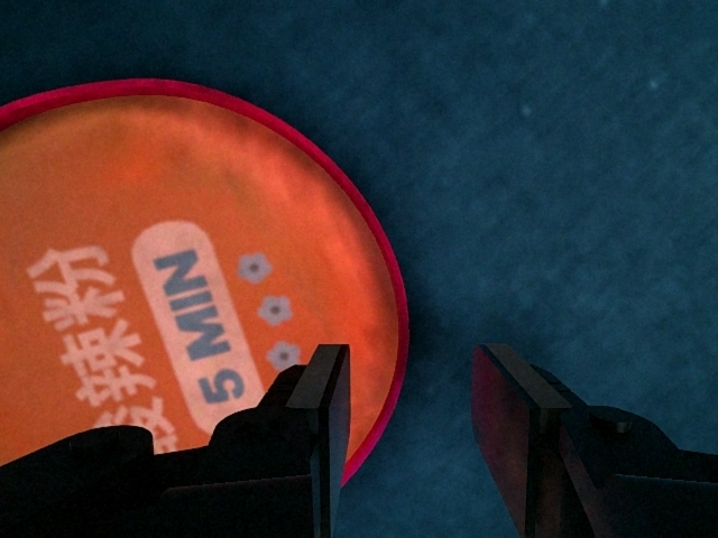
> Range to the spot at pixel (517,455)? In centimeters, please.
7.2 cm.
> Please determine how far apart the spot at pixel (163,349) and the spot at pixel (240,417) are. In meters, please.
0.057 m.
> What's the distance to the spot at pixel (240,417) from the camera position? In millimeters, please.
63 mm.
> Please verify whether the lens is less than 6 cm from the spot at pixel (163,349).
Nope.
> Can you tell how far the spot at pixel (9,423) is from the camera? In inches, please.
4.5 in.
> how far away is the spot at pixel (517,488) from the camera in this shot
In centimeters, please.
7.2 cm.
